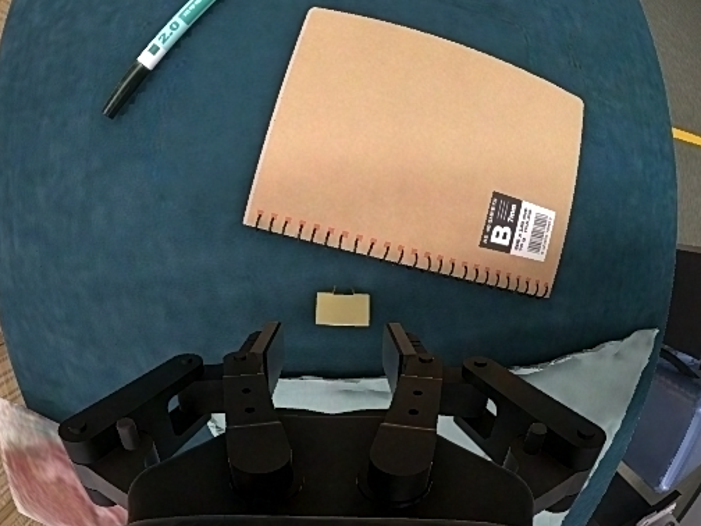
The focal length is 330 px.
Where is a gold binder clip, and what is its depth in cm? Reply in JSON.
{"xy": [331, 311], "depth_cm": 19.6}
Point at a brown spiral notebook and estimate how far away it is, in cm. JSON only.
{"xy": [424, 132], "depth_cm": 18.7}
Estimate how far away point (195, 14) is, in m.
0.179
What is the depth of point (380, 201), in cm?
19.0
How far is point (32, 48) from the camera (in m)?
0.186
